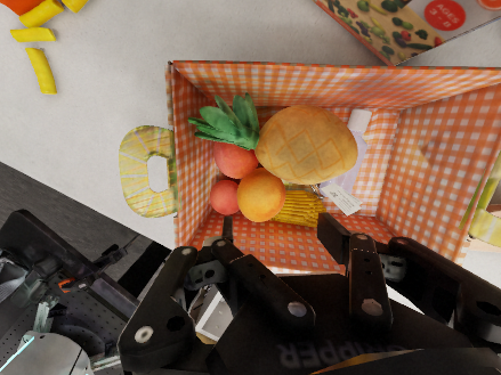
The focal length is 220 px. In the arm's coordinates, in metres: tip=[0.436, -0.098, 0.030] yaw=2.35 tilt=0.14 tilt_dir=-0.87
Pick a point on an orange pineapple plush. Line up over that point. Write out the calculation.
Orange pineapple plush: at (307, 133)
Where the gripper would land: (270, 201)
Error right in the picture ≈ 0.029 m
Error up in the picture ≈ 0.065 m
Picture right, in the arm's axes = (cos(yaw), sin(yaw)) = (cos(2.35), sin(2.35)) = (-0.703, 0.711)
Picture up, in the arm's axes = (-sin(yaw), cos(yaw)) = (-0.711, -0.703)
Move = error right × picture right + error up × picture up = 0.029 × (-0.703, 0.711) + 0.065 × (-0.711, -0.703) = (-0.067, -0.025) m
Target = tip + move = (0.436, -0.098) + (-0.067, -0.025) = (0.369, -0.123) m
Distance to move = √((-0.067)² + (-0.025)²) = 0.072 m
Already lined up (within 0.02 m)? 0.072 ≥ 0.02, so no
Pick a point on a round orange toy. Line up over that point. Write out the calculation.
Round orange toy: at (258, 184)
Where the gripper would land: (270, 201)
Error right in the picture ≈ -0.013 m
Error up in the picture ≈ 0.017 m
Picture right, in the arm's axes = (cos(yaw), sin(yaw)) = (cos(2.35), sin(2.35)) = (-0.703, 0.711)
Picture up, in the arm's axes = (-sin(yaw), cos(yaw)) = (-0.711, -0.703)
Move = error right × picture right + error up × picture up = -0.013 × (-0.703, 0.711) + 0.017 × (-0.711, -0.703) = (-0.003, -0.021) m
Target = tip + move = (0.436, -0.098) + (-0.003, -0.021) = (0.433, -0.119) m
Distance to move = √((-0.003)² + (-0.021)²) = 0.021 m
Already lined up (within 0.02 m)? 0.021 ≥ 0.02, so no
